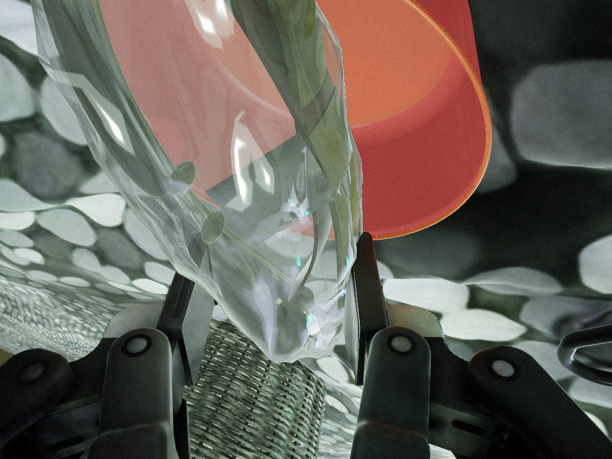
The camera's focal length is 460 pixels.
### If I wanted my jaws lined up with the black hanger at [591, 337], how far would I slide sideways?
With respect to the gripper tips, the lateral displacement of the black hanger at [591, 337] is 13 centimeters to the right.

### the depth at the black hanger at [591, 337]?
The estimated depth of the black hanger at [591, 337] from the camera is 20 centimeters.

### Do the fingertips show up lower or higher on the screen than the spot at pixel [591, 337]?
The fingertips are higher in the frame.

